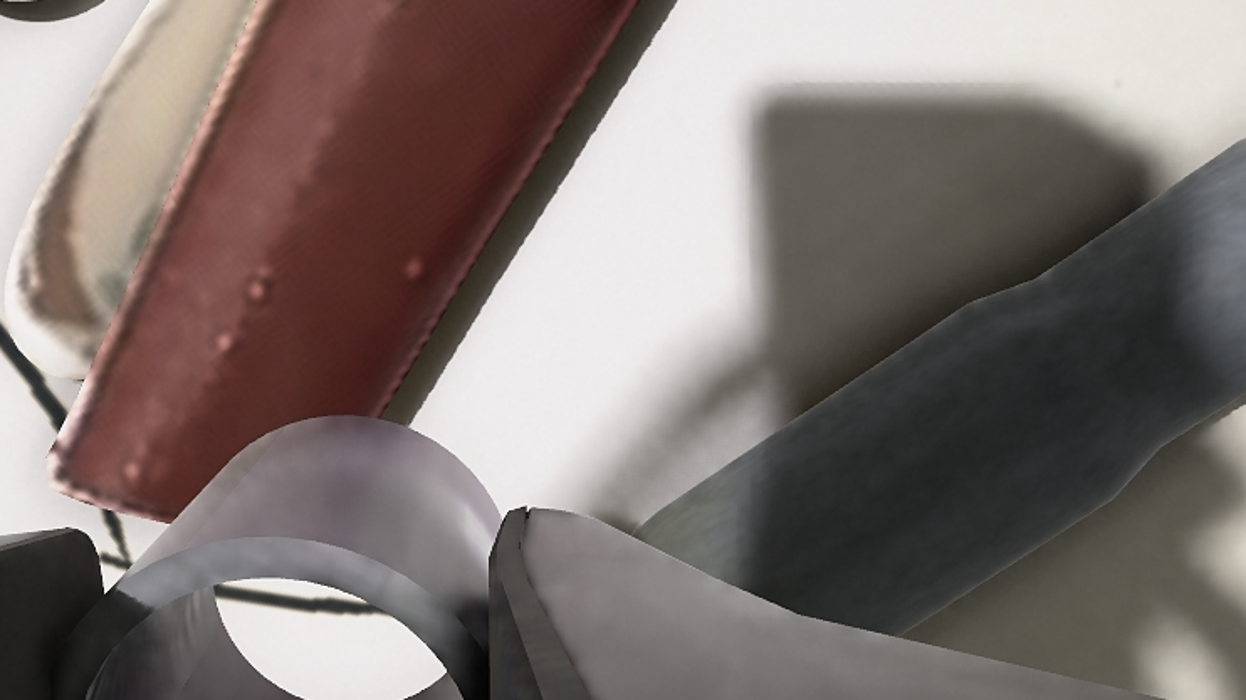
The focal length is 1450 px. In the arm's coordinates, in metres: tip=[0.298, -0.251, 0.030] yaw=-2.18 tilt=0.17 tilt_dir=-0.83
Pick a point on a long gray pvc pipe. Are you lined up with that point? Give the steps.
Long gray pvc pipe: at (958, 430)
Spot straight below the gripper: (384, 365)
Error right in the image: about 0.057 m
Error up in the image: about -0.004 m
Image right, in the arm's axes = (cos(yaw), sin(yaw)) = (cos(-2.18), sin(-2.18)) = (-0.572, -0.820)
Image up, in the arm's axes = (-sin(yaw), cos(yaw)) = (0.820, -0.572)
Move = error right * image right + error up * image up = 0.057 * (-0.572, -0.820) + (-0.004) * (0.820, -0.572) = (-0.036, -0.044) m
Target = tip + move = (0.298, -0.251) + (-0.036, -0.044) = (0.262, -0.295) m
Length of the move = sqrt((-0.036)^2 + (-0.044)^2) = 0.057 m
Lined up (within 0.02 m)? 0.057 >= 0.02, so no
